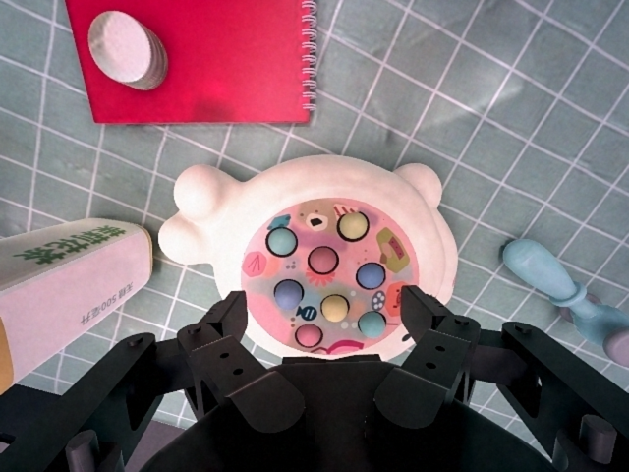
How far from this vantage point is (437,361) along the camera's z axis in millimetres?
68

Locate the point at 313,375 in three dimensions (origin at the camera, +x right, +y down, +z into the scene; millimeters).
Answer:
(0, 39, 73)

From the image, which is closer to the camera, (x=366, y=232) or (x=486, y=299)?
(x=366, y=232)

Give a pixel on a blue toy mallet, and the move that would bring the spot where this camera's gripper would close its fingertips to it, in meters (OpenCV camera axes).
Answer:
(591, 325), offset (0.240, 0.043, 0.079)

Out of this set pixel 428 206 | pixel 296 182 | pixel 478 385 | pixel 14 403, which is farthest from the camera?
pixel 14 403

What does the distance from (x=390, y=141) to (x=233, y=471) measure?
0.745 feet

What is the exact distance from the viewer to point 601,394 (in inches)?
2.45

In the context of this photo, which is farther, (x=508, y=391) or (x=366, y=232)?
(x=366, y=232)

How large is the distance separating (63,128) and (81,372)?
262 millimetres

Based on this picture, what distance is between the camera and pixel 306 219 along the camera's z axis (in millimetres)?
190

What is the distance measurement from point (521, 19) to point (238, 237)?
26.9 centimetres

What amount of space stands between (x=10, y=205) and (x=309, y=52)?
293mm

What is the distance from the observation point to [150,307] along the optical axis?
0.268 metres

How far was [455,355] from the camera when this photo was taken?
7.1cm

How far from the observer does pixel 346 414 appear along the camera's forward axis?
60mm

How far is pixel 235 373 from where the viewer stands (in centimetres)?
6.8

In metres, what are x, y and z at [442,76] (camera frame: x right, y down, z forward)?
(0.102, -0.127, 0.206)

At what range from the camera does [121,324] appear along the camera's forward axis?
0.898 ft
